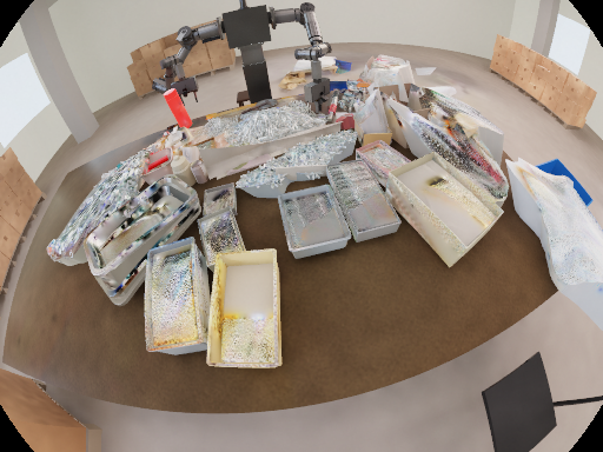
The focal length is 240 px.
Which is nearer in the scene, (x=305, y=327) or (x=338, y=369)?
(x=338, y=369)

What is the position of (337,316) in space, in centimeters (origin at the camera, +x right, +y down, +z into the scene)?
(8.9, 22.2, 56.4)

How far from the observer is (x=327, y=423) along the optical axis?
790 millimetres

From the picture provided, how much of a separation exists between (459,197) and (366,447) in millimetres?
1067

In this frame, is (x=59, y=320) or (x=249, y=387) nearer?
(x=249, y=387)

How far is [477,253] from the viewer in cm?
61.5

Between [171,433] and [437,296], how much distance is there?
1314mm

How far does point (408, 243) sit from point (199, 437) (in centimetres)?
123.0

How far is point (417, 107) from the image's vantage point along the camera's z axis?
1.013m

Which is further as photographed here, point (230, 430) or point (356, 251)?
point (230, 430)

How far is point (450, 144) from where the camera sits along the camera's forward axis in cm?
73.6

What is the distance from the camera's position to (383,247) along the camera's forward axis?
26.21 inches

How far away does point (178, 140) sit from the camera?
3.443ft

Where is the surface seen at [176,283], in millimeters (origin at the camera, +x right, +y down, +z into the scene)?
(-313, 143, 536)

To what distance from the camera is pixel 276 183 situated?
779 millimetres

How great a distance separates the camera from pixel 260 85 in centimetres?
144.2

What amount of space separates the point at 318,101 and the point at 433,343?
1.107m

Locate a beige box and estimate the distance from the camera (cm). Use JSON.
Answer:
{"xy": [455, 215], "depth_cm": 60.5}

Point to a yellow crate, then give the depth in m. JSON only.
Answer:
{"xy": [247, 338], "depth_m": 0.494}
